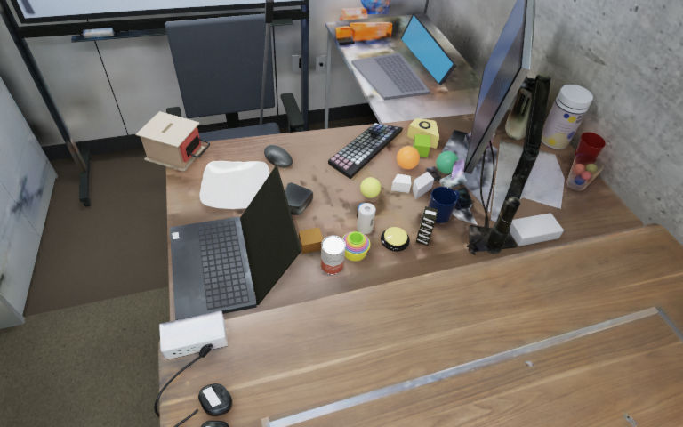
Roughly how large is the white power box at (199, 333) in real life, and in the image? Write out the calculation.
True span: about 14.4 cm
Edges: (160, 342), (225, 328)
Span in the image = sqrt((225 - 160)^2 + (342 - 328)^2) = 66 px
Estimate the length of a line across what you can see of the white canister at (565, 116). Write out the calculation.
True span: about 11.0 cm
Edges: (550, 109), (579, 123)
Span in the image = sqrt((579 - 550)^2 + (123 - 109)^2) = 32 px
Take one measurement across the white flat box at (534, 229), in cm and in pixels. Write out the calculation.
True span: about 15.0 cm
Edges: (510, 234), (559, 224)
Span in the image = sqrt((559 - 510)^2 + (234 - 224)^2) = 50 px
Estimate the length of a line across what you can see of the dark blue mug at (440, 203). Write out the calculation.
True span: about 7.7 cm
Edges: (429, 199), (453, 209)
Span in the image = sqrt((453 - 429)^2 + (209 - 199)^2) = 26 px
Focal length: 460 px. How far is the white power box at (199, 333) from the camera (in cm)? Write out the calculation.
Depth = focal length * true span / span in the image = 460 * 14.4 / 66 = 100.4 cm
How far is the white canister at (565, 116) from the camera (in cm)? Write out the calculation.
Depth = focal length * true span / span in the image = 460 * 11.0 / 32 = 158.1 cm
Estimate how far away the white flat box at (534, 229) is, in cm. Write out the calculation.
Depth = focal length * true span / span in the image = 460 * 15.0 / 50 = 138.0 cm
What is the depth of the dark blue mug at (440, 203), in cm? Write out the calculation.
Depth = focal length * true span / span in the image = 460 * 7.7 / 26 = 136.2 cm
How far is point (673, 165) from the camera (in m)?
1.369
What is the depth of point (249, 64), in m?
2.056
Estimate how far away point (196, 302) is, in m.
1.200
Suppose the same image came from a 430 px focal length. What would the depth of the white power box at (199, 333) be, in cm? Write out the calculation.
Depth = focal length * true span / span in the image = 430 * 14.4 / 66 = 93.8 cm
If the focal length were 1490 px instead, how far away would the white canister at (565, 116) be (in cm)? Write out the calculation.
Depth = focal length * true span / span in the image = 1490 * 11.0 / 32 = 512.2 cm
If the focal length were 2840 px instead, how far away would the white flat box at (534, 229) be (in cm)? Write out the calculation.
Depth = focal length * true span / span in the image = 2840 * 15.0 / 50 = 852.0 cm
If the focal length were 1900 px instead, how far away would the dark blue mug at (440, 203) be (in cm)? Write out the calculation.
Depth = focal length * true span / span in the image = 1900 * 7.7 / 26 = 562.7 cm
